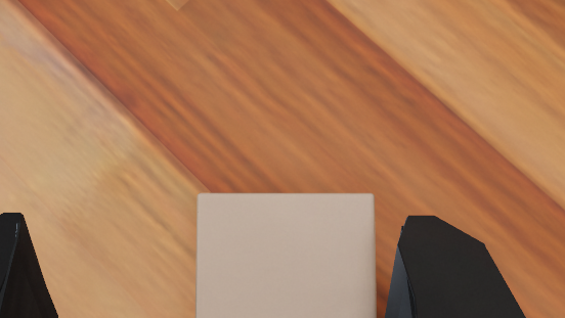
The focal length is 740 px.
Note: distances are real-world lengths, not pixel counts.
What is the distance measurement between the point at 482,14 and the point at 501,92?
0.072ft

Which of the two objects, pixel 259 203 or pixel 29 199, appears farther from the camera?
pixel 29 199

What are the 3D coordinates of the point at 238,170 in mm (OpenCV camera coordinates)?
(-11, 3, 190)

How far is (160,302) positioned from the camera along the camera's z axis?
7.20 inches

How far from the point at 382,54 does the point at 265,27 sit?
32 mm

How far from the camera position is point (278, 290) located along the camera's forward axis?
0.120 meters

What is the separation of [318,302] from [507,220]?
82 millimetres

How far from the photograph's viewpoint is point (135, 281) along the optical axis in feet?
0.605

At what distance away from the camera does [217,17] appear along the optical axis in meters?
0.199

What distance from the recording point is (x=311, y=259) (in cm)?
12.1

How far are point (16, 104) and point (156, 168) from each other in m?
0.042

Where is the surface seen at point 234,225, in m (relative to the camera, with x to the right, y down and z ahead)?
(-0.008, 0.011, 0.123)

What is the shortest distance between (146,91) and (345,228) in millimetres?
92

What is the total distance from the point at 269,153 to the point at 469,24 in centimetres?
6.3

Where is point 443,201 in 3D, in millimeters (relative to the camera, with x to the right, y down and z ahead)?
(40, 11, 185)

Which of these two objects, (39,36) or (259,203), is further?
(39,36)

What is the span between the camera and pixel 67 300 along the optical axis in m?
0.184

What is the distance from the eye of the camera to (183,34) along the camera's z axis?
0.652 ft

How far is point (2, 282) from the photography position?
0.094m

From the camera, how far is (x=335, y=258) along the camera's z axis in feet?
0.395

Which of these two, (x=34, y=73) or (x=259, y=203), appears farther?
(x=34, y=73)
